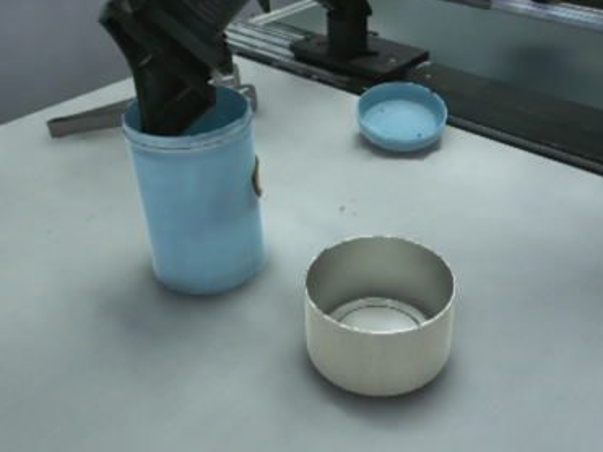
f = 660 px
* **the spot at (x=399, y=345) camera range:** 45.8 cm
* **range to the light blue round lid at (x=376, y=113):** 84.1 cm
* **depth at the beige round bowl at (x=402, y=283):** 55.9 cm
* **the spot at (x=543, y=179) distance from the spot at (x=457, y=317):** 25.8 cm
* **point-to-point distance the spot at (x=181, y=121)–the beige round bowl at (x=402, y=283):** 22.6 cm
